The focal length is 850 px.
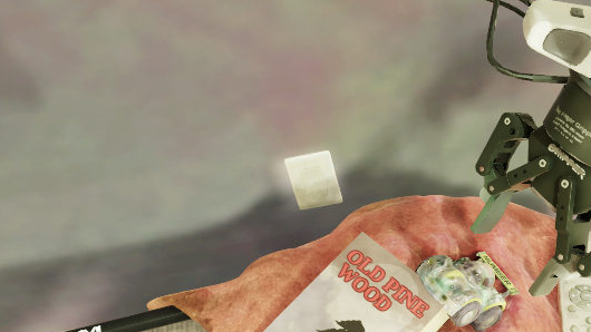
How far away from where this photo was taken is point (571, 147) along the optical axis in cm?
61.3

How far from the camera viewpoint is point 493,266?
74.6 centimetres

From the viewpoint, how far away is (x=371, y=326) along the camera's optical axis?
0.701 meters

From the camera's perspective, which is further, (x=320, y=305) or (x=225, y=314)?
(x=225, y=314)

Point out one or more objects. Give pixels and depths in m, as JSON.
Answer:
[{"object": "long black stick", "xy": [136, 320], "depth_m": 0.831}, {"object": "toy car", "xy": [472, 282], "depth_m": 0.706}]

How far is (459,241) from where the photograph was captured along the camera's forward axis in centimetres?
78.1

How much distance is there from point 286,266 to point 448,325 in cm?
17.9

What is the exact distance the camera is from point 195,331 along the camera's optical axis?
83.3 cm

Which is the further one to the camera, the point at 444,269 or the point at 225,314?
the point at 225,314

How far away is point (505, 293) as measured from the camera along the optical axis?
2.391 ft

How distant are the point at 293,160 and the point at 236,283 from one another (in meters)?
0.488

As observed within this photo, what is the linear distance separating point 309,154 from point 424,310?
62.2cm

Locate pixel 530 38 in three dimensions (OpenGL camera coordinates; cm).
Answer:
(16.3, 8.9, -58.9)

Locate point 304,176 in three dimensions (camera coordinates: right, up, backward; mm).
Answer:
(15, -16, -1321)

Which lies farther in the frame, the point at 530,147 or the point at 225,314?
the point at 225,314

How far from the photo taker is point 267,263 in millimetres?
831

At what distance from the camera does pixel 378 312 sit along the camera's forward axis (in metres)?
0.707

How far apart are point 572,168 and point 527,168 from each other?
0.036 metres
